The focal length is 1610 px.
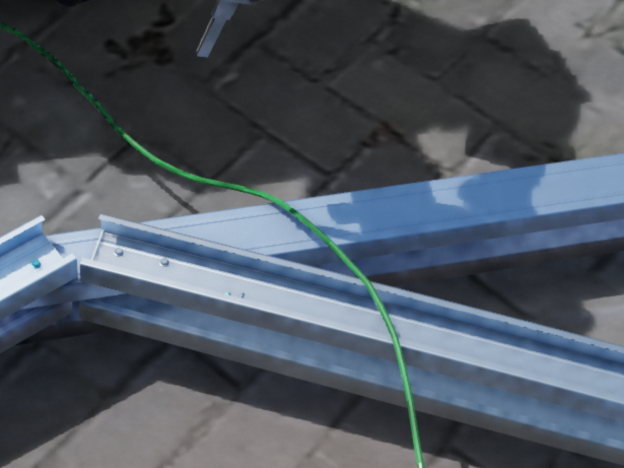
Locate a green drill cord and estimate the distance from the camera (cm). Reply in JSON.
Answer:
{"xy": [404, 369], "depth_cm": 168.9}

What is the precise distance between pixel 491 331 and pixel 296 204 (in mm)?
270

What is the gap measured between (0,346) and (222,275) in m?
0.258

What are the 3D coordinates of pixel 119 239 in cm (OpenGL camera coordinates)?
(-21.5, -0.6, -179.9)

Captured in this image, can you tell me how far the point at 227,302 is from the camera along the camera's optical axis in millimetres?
1722

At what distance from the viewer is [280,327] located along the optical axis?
173.3cm

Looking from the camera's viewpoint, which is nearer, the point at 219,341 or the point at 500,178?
the point at 219,341

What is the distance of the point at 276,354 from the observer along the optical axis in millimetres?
1775

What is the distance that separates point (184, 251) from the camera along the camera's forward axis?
179.5 cm

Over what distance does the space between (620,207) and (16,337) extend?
714 mm

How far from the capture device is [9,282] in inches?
68.80

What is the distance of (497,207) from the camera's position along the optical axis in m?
1.877

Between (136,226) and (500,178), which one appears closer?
(136,226)

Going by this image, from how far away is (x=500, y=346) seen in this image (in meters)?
1.757

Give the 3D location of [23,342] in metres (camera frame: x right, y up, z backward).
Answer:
(-0.328, -0.124, -1.829)

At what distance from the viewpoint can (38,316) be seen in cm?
177.7

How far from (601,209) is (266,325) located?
1.432ft

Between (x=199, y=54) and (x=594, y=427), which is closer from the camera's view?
(x=199, y=54)
